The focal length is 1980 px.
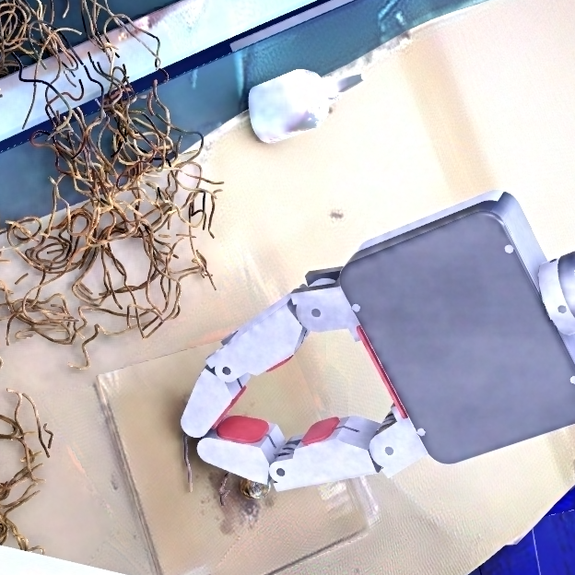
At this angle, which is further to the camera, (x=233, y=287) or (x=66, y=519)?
(x=233, y=287)

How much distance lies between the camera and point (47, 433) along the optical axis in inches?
49.29

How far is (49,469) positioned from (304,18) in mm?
1170

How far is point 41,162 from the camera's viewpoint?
4.208 ft

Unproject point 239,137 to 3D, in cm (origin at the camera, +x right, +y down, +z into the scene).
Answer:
(-3.4, -10.4, 138.7)

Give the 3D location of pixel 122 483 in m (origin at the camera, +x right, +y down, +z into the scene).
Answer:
(-0.107, 0.127, 1.281)

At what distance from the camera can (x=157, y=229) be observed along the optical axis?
1318 mm

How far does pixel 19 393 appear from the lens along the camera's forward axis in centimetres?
123.4

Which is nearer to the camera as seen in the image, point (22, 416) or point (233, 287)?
point (22, 416)

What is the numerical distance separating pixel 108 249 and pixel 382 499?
28.3cm

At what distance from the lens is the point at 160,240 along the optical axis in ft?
4.37

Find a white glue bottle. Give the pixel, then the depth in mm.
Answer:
[275,122], 1371 mm

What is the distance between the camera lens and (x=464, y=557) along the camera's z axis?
1457 millimetres

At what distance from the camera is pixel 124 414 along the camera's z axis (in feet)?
4.22

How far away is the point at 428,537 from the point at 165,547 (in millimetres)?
235

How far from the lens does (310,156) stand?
142.5 centimetres

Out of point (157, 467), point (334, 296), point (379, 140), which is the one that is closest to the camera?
point (334, 296)

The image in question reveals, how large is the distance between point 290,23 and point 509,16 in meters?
0.79
